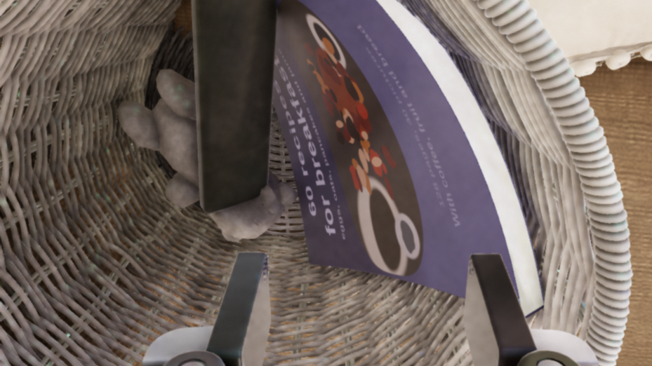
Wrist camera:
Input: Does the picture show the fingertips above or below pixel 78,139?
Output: The fingertips appear below pixel 78,139 in the picture.
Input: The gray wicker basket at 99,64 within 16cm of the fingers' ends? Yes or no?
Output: no
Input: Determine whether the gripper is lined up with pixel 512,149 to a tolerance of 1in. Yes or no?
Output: no
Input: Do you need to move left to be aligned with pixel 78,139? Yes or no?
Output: yes
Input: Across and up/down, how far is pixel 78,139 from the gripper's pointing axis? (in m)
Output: Move 0.16m left and 0.04m down.
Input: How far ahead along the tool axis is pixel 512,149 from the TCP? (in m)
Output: Still 0.10m.
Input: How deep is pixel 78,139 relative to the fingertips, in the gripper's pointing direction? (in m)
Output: I'd say 0.21m.
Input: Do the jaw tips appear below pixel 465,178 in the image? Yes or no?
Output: Yes.
